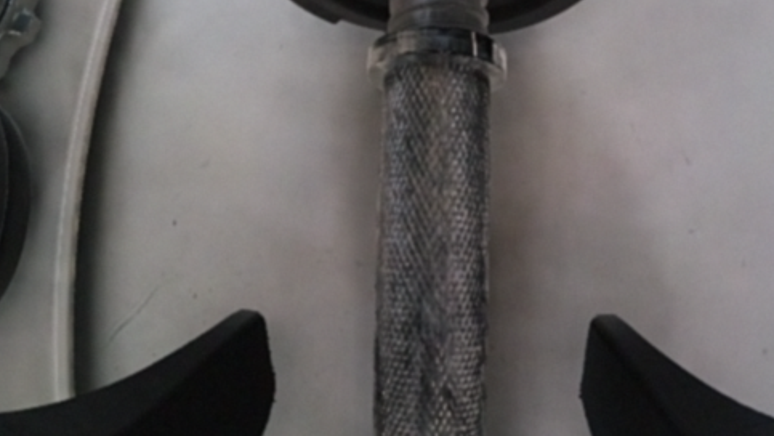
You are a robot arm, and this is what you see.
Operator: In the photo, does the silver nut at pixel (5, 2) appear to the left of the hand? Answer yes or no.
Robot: yes
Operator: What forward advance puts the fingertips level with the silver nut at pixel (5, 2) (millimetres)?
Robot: About 65 millimetres.
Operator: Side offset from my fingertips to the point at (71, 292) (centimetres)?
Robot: I'd say 11.2 centimetres left.
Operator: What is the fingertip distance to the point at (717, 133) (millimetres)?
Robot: The fingertips are 127 millimetres from the point at (717, 133).
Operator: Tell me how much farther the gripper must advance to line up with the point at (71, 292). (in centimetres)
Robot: That'd be 1.8 centimetres.
